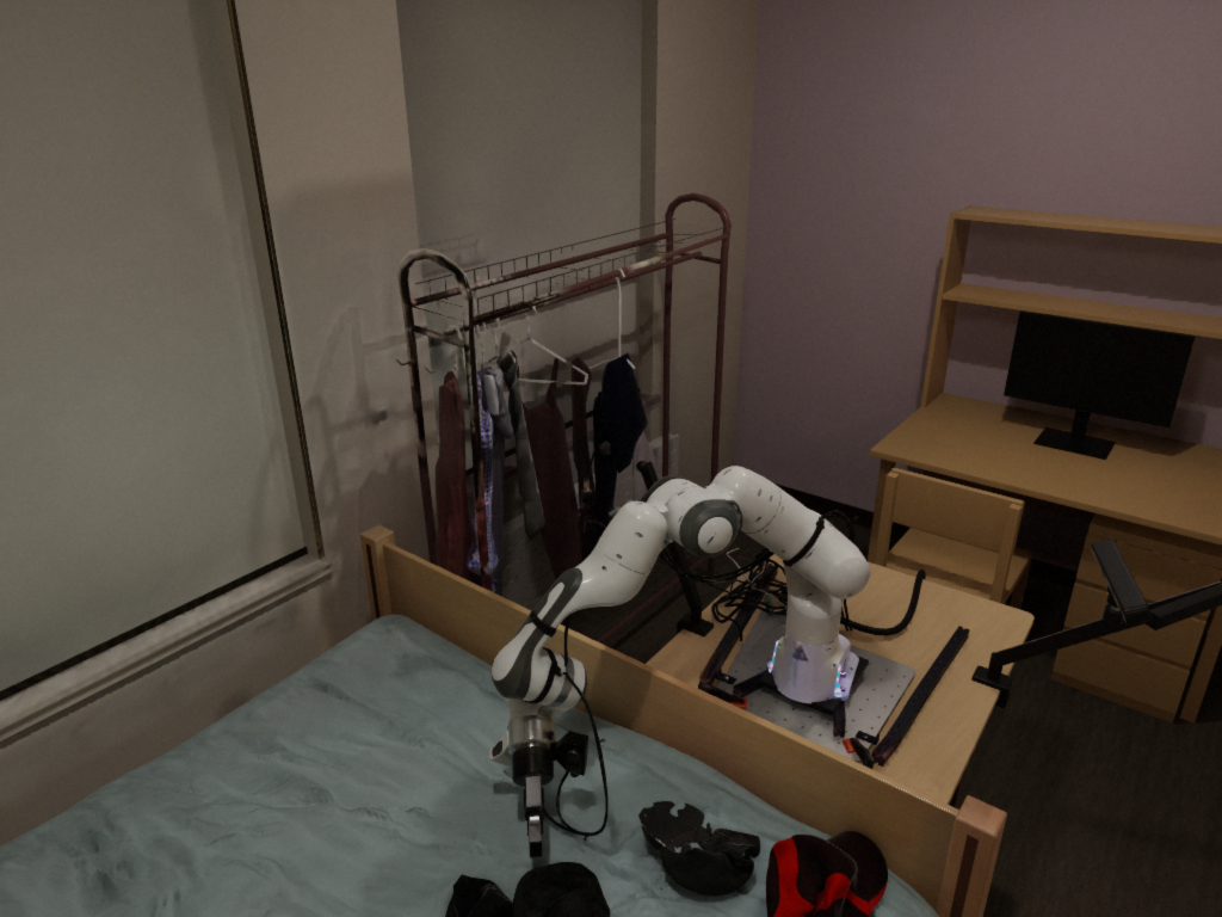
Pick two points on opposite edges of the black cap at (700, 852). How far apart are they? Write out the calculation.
Actual span: about 21.7 cm
Edge pixels: (642, 825), (750, 876)
Apparent span = sqrt((750 - 642)^2 + (876 - 825)^2) = 119 px
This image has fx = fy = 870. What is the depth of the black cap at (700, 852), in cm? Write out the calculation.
Distance = focal length * actual span / apparent span = 870 * 21.7 / 119 = 158.6 cm
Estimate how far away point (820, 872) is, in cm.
141.5
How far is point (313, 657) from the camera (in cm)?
265.8
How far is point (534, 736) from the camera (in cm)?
156.4
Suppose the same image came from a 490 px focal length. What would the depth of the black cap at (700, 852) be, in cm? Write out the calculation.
Distance = focal length * actual span / apparent span = 490 * 21.7 / 119 = 89.4 cm
